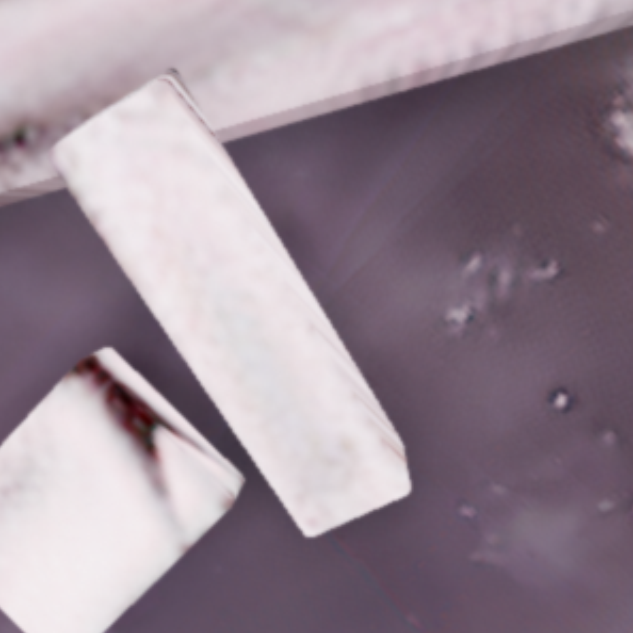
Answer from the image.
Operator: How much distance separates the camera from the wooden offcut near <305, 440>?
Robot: 0.218 meters
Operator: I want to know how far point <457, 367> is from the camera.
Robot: 0.247 meters
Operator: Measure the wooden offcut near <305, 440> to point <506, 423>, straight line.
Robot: 0.061 meters
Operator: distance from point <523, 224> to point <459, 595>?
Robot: 0.102 meters
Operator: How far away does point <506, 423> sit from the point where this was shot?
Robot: 0.248 meters
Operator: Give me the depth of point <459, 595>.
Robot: 0.254 meters
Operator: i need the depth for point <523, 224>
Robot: 0.242 meters
